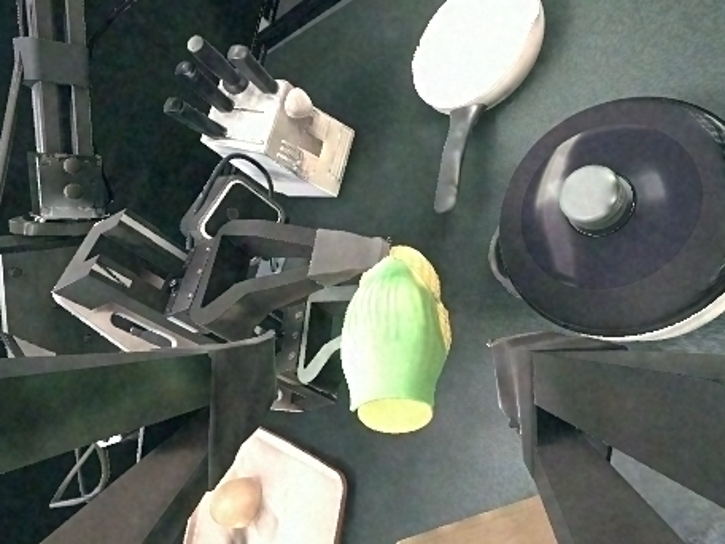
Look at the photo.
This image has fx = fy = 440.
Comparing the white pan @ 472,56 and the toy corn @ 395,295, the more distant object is the white pan.
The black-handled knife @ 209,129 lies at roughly 38.1 cm from the camera.
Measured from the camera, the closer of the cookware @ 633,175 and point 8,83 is the cookware @ 633,175.
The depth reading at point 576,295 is 18.7 cm.
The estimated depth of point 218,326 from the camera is 18.6 cm.
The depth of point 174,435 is 8.7 cm.
